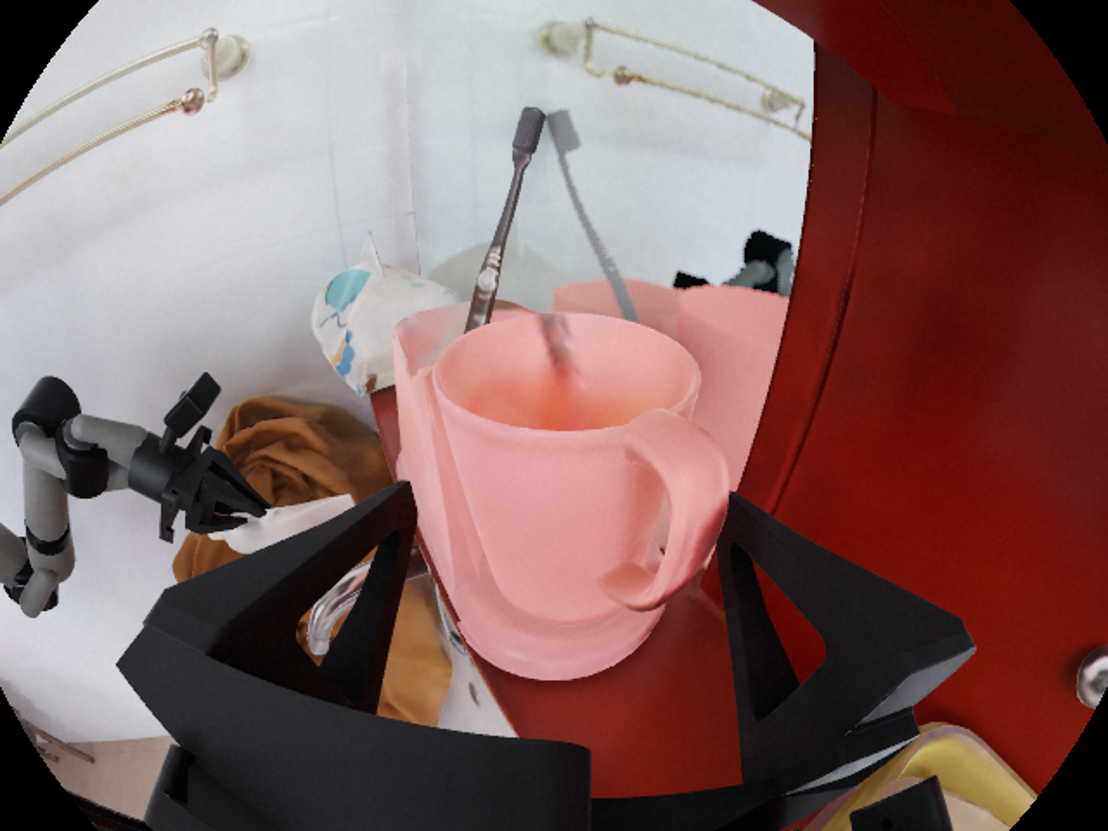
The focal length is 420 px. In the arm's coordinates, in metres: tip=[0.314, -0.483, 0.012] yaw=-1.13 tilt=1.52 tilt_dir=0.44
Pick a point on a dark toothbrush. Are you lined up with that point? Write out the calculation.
Dark toothbrush: pixel (530, 134)
Where the gripper would land if it went straight down: (564, 586)
Gap right in the image ≈ -0.022 m
Gap up in the image ≈ 0.140 m
Image right, in the arm's axes = (cos(yaw), sin(yaw)) = (cos(-1.13), sin(-1.13)) = (0.427, -0.904)
Image up, in the arm's axes = (-sin(yaw), cos(yaw)) = (0.904, 0.427)
Move = gap right · image right + gap up · image up = -0.022 · (0.427, -0.904) + 0.140 · (0.904, 0.427) = (0.117, 0.080) m
Goal = tip + move = (0.314, -0.483) + (0.117, 0.080) = (0.431, -0.403) m
Distance to move = √(0.117² + 0.080²) = 0.142 m
Lined up (within 0.02 m)? 0.142 ≥ 0.02, so no
